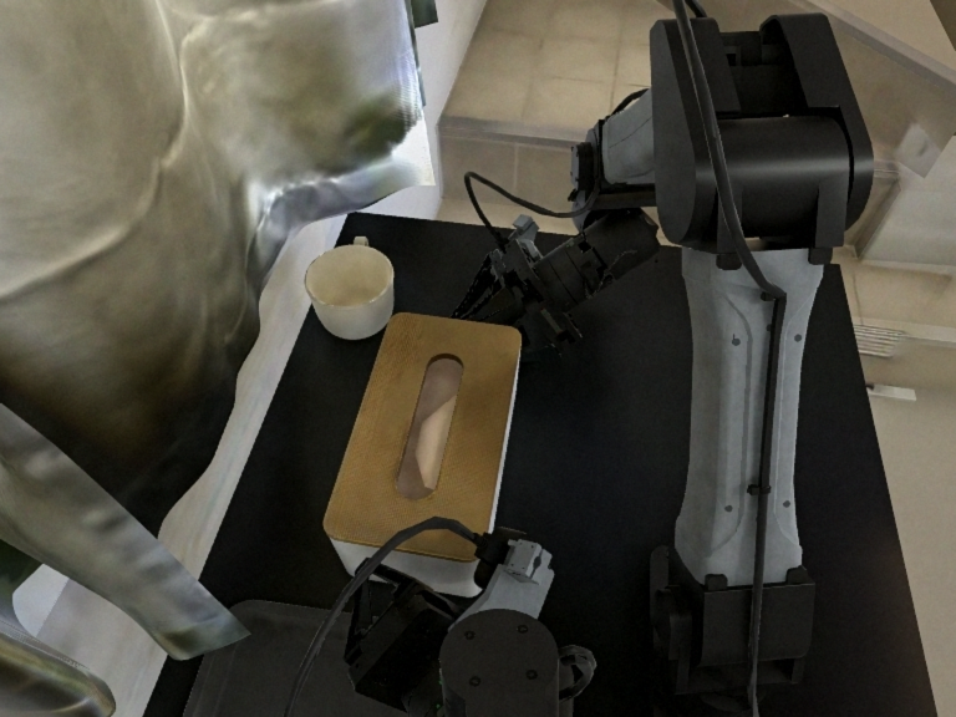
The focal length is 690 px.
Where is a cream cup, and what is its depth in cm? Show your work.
Pixel: (361, 288)
Edges: (334, 247), (375, 333)
Size in the image = sqrt((375 - 334)^2 + (333 - 247)^2) = 95 px
Actual size ≈ 10.1 cm
Distance = focal length * actual size / size in the image = 690 * 10.1 / 95 = 73.4 cm
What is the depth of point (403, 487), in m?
0.559
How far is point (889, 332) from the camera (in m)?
1.437
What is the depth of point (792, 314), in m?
0.361
